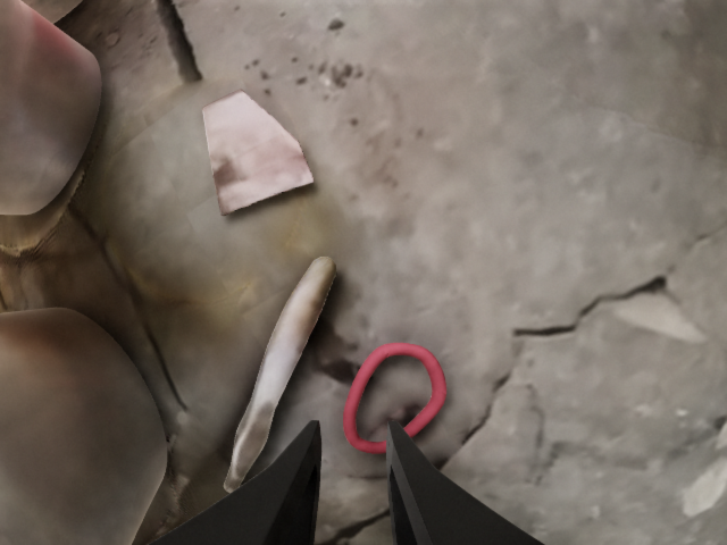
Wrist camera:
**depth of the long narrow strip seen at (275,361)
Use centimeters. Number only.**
11.0

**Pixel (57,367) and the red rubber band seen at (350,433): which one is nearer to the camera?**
pixel (57,367)

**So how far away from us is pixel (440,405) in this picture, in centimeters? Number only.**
11.7

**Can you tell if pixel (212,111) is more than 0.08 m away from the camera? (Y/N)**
Y

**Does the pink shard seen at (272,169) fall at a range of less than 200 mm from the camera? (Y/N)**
Y

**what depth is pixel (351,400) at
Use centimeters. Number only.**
11.8

